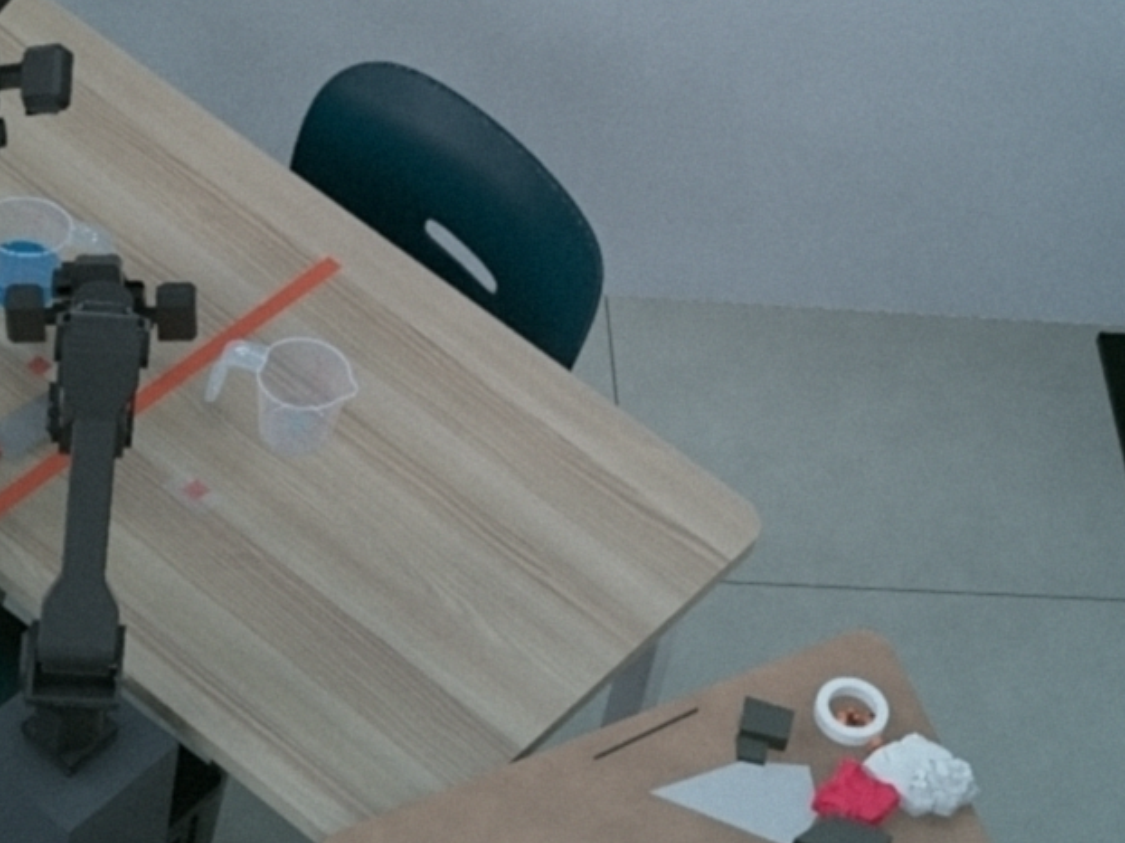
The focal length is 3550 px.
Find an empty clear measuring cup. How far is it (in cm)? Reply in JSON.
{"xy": [315, 373], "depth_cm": 350.9}
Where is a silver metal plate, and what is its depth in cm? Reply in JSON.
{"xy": [17, 429], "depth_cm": 345.3}
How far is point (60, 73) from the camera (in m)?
3.318
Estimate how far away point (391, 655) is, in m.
3.336
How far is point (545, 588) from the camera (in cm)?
342.3
